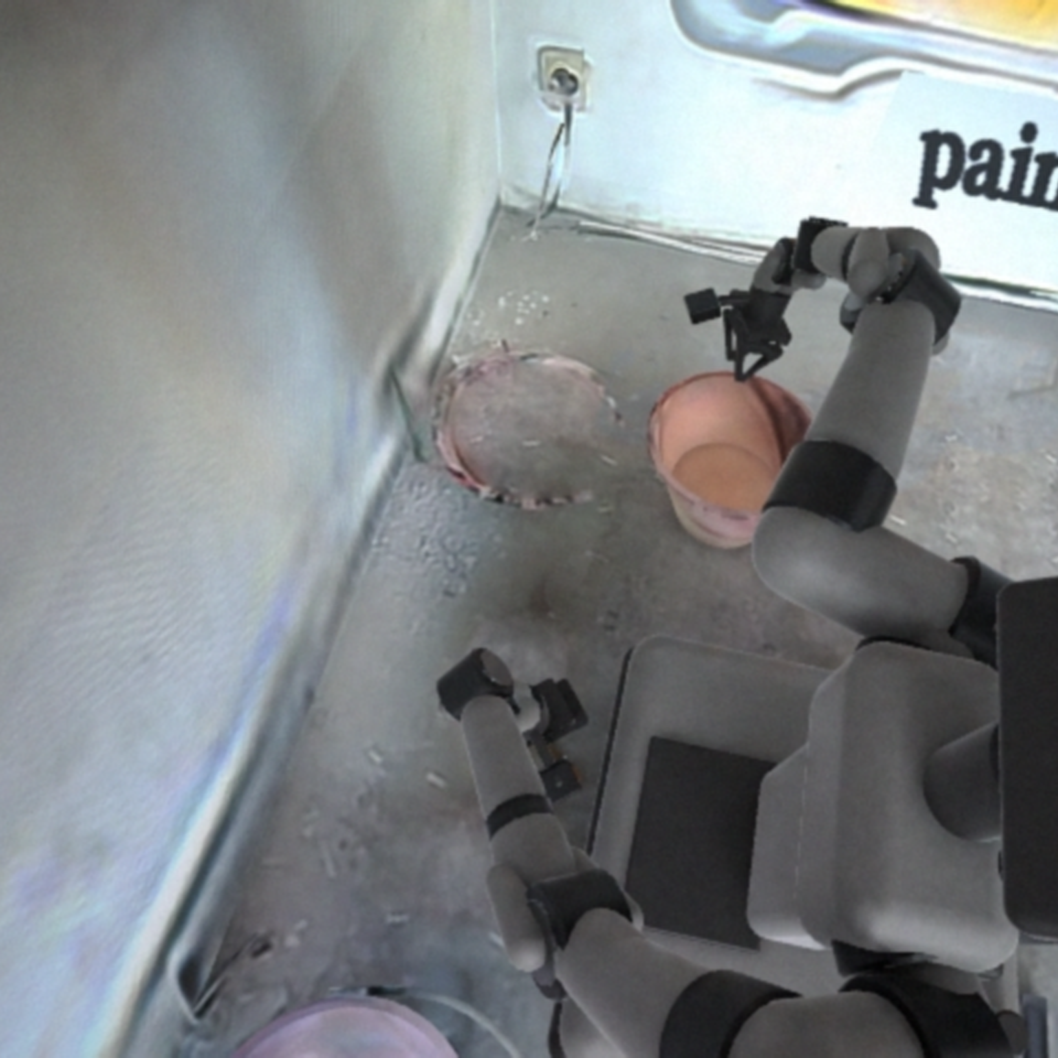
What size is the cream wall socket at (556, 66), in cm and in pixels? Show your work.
Actual size ≈ 8.5 cm
Edge pixels: (531, 64), (583, 69)
Apparent size = √((583 − 531)² + (69 − 64)²) = 52 px
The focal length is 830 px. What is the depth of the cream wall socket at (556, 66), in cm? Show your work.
Depth = focal length × actual size / apparent size = 830 × 8.5 / 52 = 135.7 cm
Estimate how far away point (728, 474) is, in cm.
130.3
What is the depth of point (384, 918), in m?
1.033
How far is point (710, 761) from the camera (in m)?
0.941
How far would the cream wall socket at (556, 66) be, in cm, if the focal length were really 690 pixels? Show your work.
Depth = focal length × actual size / apparent size = 690 × 8.5 / 52 = 112.8 cm
